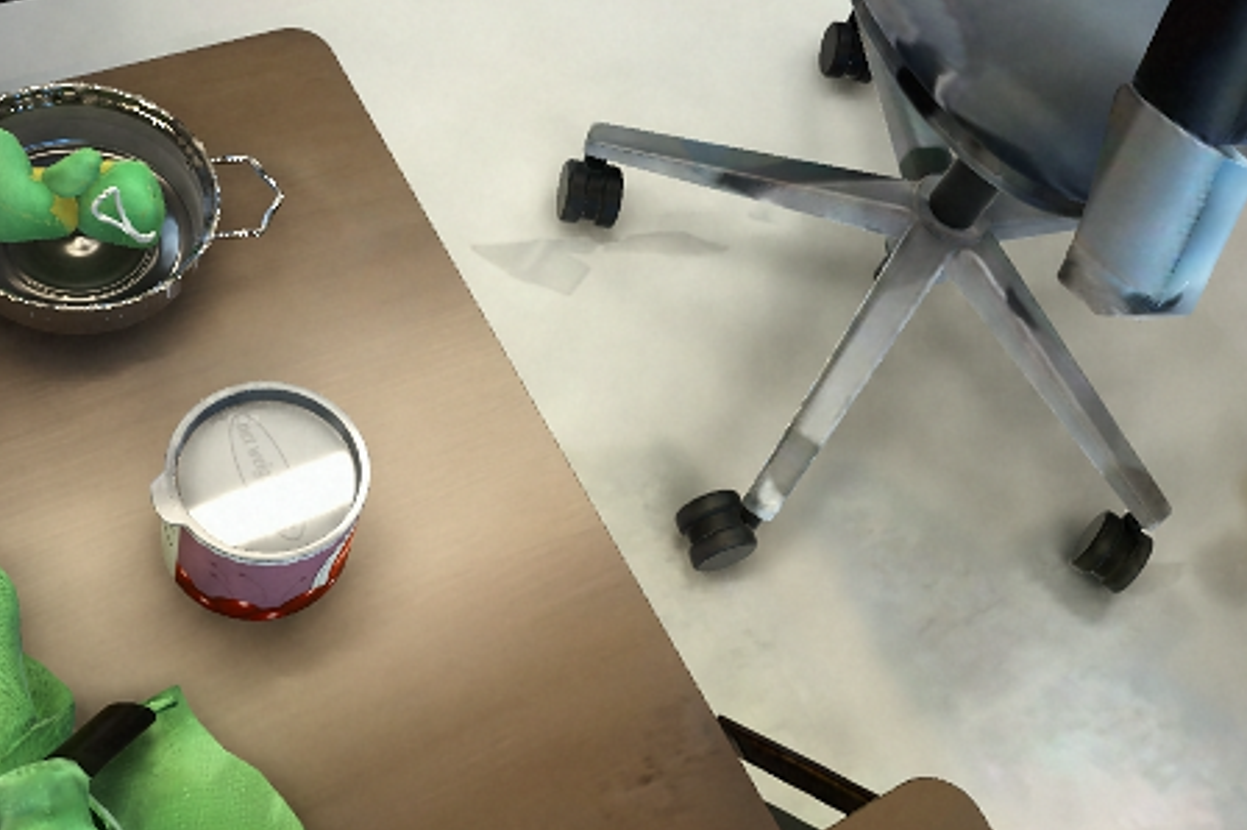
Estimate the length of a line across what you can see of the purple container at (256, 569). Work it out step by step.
Actual size ≈ 5.8 cm
Opposite edges: (170, 572), (345, 567)
Size in pixels = √((345 − 170)² + (572 − 567)²) = 175 px
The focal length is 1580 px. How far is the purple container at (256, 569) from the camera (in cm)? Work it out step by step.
Distance from the camera = focal length × actual size / size in pixels = 1580 × 5.8 / 175 = 52.4 cm
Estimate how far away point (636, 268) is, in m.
1.551
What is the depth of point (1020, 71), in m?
1.072
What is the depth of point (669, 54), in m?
1.703
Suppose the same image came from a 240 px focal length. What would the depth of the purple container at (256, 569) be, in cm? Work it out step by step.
Distance from the camera = focal length × actual size / size in pixels = 240 × 5.8 / 175 = 8.0 cm
